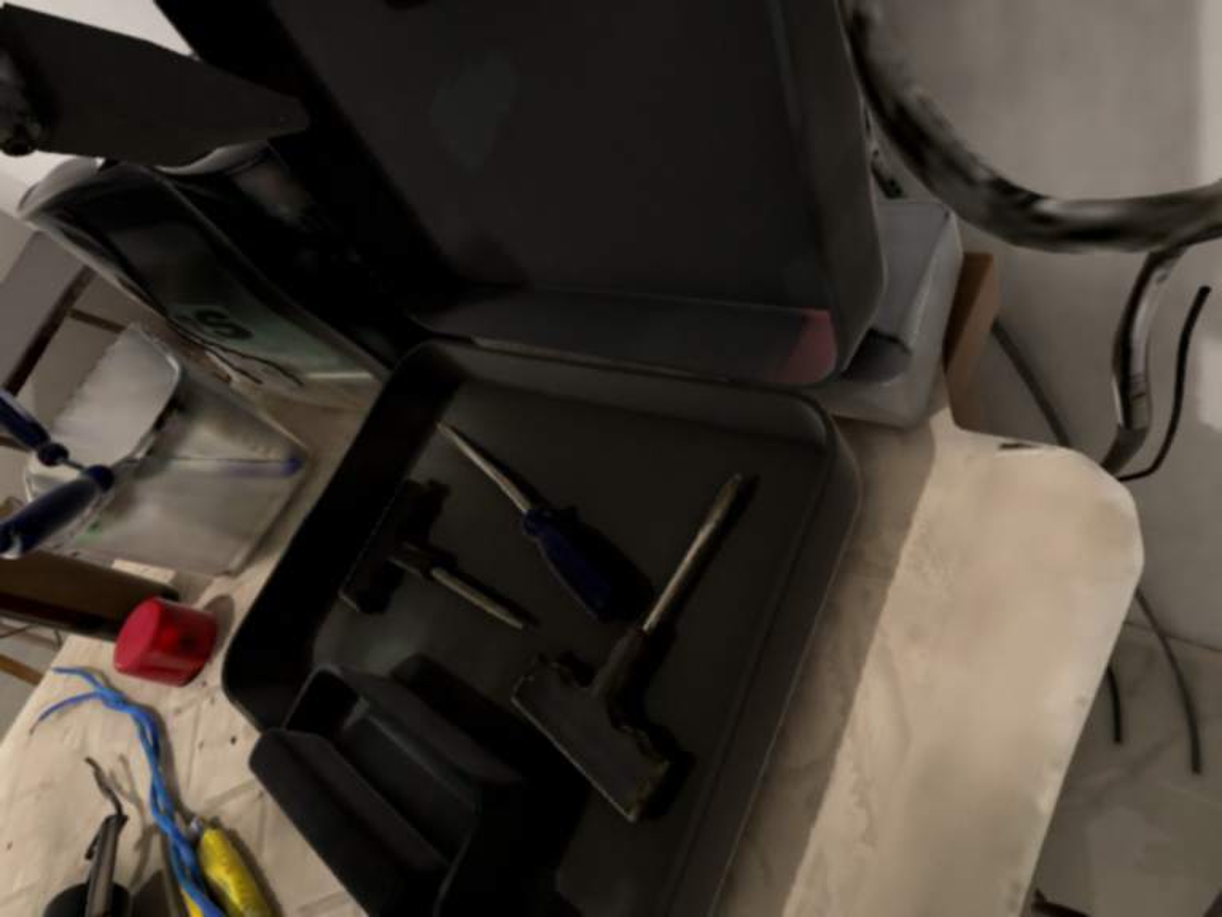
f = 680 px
What's the minimum gripper opening that fits around the red cap seen at 183,634 (inches)?
Around 2.5 inches
Looking at this photo, what's the depth of the white plastic tub seen at 202,448 (inches)?
Around 18.5 inches
Need depth of the red cap seen at 183,634 from the camera. Answer in inches.
Around 19.0 inches
